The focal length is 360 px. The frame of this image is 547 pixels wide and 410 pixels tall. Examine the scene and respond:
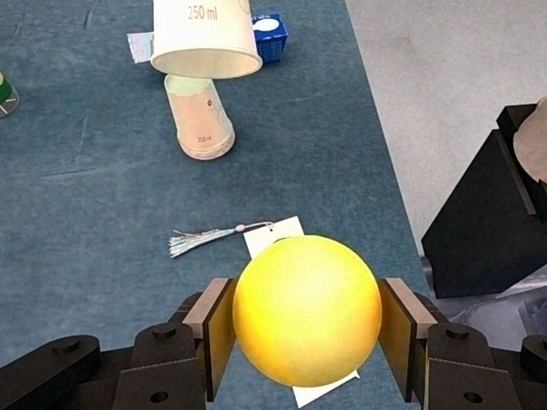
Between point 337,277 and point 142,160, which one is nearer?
point 337,277

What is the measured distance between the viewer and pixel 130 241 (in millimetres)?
446

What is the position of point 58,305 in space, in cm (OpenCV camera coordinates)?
(-23.6, 11.3, 41.0)

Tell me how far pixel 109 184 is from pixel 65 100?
183 mm

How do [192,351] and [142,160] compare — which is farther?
[142,160]

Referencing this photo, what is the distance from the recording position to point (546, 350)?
2.63 inches

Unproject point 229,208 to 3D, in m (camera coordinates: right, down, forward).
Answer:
(-0.053, 0.006, 0.461)

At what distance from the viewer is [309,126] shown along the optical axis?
525 mm

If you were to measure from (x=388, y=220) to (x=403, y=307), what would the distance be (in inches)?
14.15

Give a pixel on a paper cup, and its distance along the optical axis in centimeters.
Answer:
(202, 118), 45.5 centimeters

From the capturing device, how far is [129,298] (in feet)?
1.338

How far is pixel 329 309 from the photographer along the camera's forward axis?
0.096 m

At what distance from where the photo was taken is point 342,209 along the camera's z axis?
44.8 centimetres

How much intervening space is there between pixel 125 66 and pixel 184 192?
271 mm

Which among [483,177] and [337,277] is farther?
[483,177]

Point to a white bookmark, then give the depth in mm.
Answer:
(253, 237), 435 mm

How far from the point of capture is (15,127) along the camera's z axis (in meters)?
0.562

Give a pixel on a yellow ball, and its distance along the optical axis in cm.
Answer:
(315, 338), 9.5 cm

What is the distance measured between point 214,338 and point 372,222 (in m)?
0.369

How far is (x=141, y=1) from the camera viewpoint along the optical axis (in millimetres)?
710
